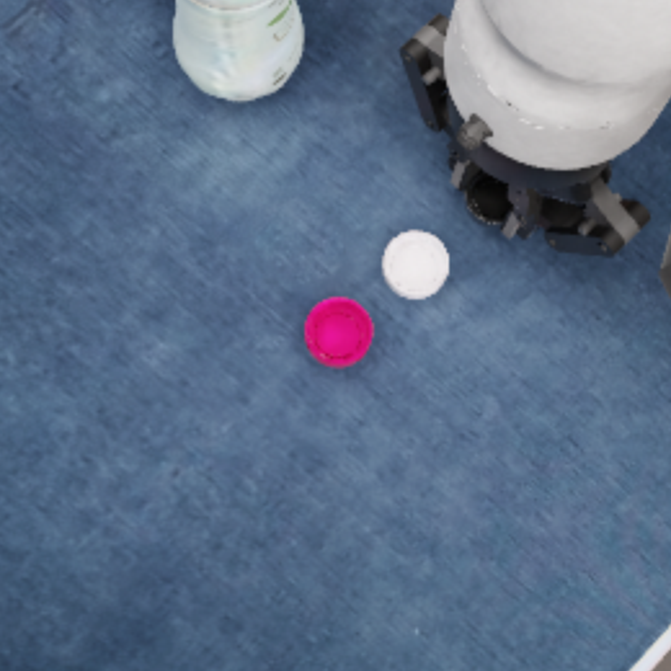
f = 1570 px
Q1. Please tell me the depth of the pink cap near (331, 341) as seen from the camera.
A1. 77.1 cm

Q2. Please tell me the depth of the spot at pixel (409, 236) as seen from the camera.
A2. 77.7 cm

Q3. Please tell me the depth of the white cap near (409, 277) as seen from the camera.
A3. 77.9 cm

Q4. Please tell me the depth of the spot at pixel (553, 138) as seen from the camera.
A4. 56.1 cm

Q5. Please tell me the depth of the spot at pixel (636, 68) as seen from the camera.
A5. 49.6 cm

Q6. Please tell me the depth of the spot at pixel (605, 210) as seen from the camera.
A6. 66.7 cm

Q7. Let me know the depth of the spot at pixel (305, 336).
A7. 76.0 cm

